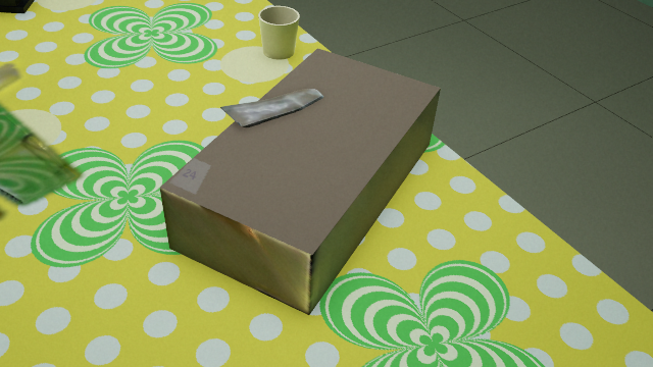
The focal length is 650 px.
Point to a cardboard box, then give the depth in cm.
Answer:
(265, 233), 49.1 cm

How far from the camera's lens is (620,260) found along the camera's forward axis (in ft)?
4.96

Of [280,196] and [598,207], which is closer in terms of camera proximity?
[280,196]

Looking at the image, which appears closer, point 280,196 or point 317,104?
point 280,196

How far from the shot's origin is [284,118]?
1.969ft

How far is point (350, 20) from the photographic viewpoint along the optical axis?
2.31 metres

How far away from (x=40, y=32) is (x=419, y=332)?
2.055 feet

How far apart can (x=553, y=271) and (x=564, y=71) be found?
5.616 ft

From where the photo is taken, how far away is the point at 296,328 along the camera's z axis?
516 mm

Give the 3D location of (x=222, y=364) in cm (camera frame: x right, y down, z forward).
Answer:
(-7.7, 13.6, 48.9)

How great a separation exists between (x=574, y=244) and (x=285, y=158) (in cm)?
117.7

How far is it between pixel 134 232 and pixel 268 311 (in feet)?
0.49

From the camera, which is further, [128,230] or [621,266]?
[621,266]

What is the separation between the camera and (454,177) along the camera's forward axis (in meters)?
0.66

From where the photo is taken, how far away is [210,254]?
1.783 ft

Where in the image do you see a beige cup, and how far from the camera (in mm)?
(277, 48), 802 mm

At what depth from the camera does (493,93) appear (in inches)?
79.12

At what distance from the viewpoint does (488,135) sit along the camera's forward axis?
184.8 cm

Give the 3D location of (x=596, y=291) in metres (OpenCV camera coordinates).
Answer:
(0.232, 0.092, 0.561)
